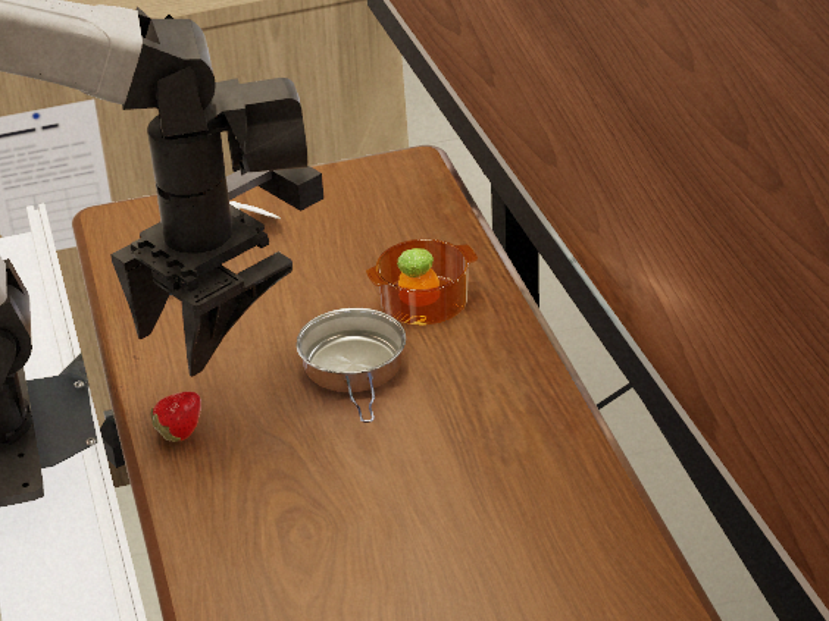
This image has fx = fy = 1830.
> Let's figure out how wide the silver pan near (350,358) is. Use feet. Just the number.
0.3
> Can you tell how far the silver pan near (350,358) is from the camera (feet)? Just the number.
5.4
